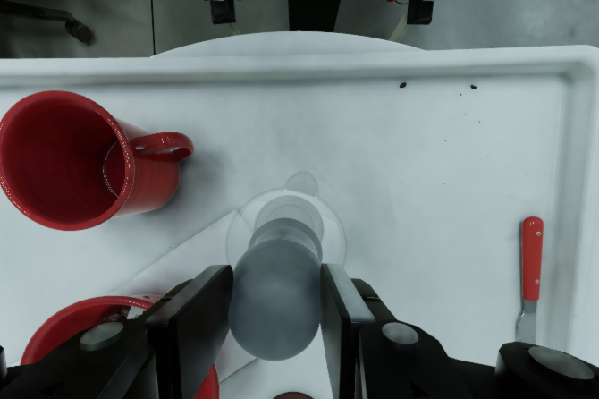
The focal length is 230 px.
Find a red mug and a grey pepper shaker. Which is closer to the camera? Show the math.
Red mug: pixel (77, 187), depth ≈ 20.2 cm
Grey pepper shaker: pixel (269, 299), depth ≈ 6.6 cm
Compare the depths: 6.6 < 20.2
Closer: grey pepper shaker
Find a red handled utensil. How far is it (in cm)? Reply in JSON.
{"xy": [534, 261], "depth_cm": 23.4}
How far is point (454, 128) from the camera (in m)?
0.23
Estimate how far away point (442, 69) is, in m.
0.21
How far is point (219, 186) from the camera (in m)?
0.23
